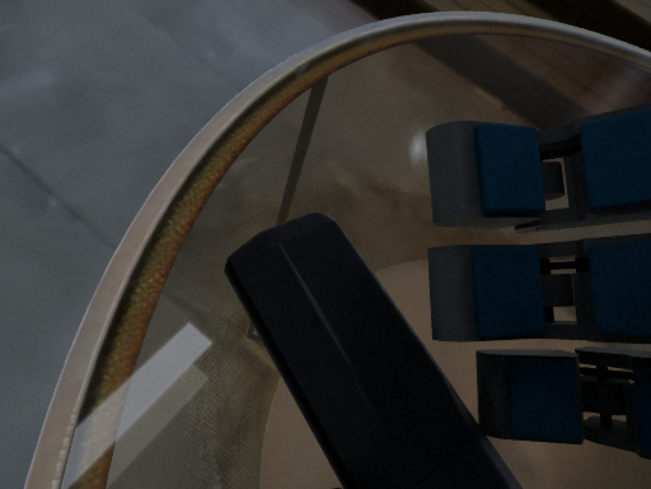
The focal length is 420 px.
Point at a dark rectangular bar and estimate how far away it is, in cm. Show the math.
Location: (310, 262)
Endpoints: (305, 419), (420, 340)
Size in pixels = sqrt((420 - 305)^2 + (419 - 340)^2) = 140 px
Physical size: about 4.0 cm
Distance from the camera = focal length * physical size / size in pixels = 420 * 4.0 / 140 = 12.0 cm
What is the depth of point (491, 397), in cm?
12.6
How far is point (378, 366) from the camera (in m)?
0.115
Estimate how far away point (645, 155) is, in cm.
9.9
